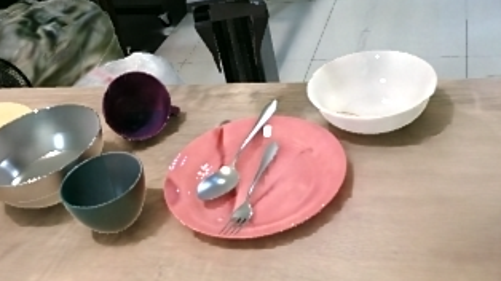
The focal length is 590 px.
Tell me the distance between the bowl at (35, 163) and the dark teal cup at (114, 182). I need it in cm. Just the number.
16.7
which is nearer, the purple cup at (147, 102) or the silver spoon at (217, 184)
silver spoon
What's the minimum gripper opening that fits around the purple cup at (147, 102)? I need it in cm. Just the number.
10.3
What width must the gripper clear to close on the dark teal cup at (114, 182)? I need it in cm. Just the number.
10.1
